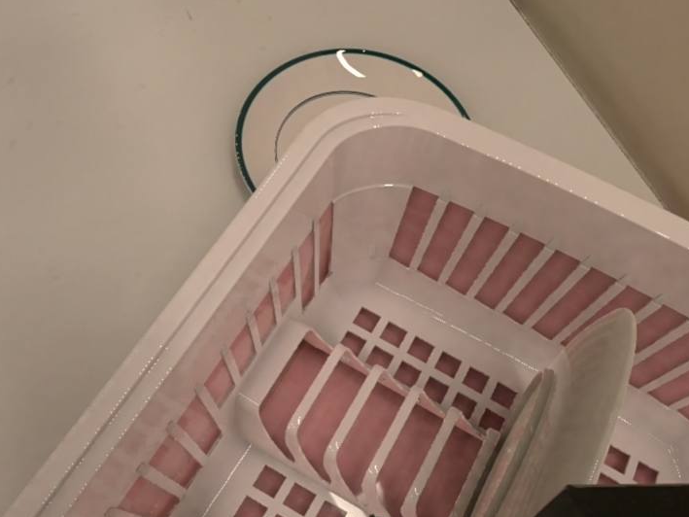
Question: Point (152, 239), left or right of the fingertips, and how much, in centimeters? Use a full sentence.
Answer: Centering the tool tip on point (152, 239) calls for a sideways translation of 13.0 cm left.

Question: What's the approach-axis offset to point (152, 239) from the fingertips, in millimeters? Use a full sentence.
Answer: Along the gripper's pointing direction, point (152, 239) lies ahead of the fingertips by 279 mm.

